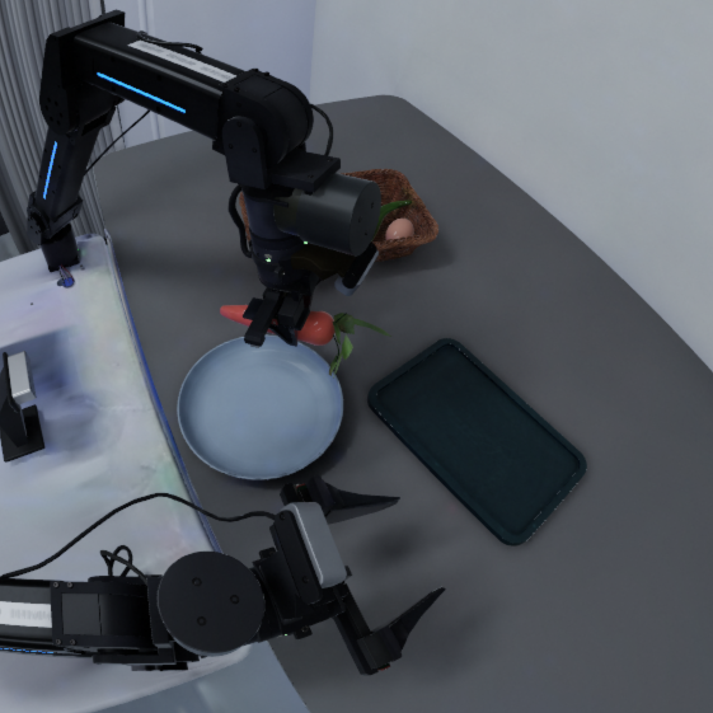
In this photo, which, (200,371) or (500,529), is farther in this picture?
(200,371)

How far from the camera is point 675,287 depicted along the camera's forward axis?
69.8 centimetres

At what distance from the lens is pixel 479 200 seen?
0.891 meters

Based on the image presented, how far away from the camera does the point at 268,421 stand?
0.580 m

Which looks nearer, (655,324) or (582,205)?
(655,324)

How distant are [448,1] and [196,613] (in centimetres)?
115.0

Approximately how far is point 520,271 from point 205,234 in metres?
0.531

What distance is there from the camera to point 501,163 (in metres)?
0.955

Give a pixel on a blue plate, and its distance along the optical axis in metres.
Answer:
(270, 385), 0.609 metres

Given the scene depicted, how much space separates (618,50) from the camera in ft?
1.967

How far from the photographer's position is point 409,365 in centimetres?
63.9

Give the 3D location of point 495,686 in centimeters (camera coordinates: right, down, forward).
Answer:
(13.8, 34.6, 41.6)

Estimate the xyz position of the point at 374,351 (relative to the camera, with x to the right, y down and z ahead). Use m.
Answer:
(0.024, -0.007, 0.660)

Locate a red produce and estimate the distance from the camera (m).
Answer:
(319,322), 0.515 m

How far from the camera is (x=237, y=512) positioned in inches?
20.27

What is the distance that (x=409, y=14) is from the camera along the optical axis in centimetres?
98.7

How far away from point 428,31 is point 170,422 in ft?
3.308

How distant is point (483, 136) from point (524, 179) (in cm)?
14.5

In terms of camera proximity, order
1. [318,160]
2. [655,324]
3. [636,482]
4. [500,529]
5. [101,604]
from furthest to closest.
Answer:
[655,324], [636,482], [500,529], [318,160], [101,604]
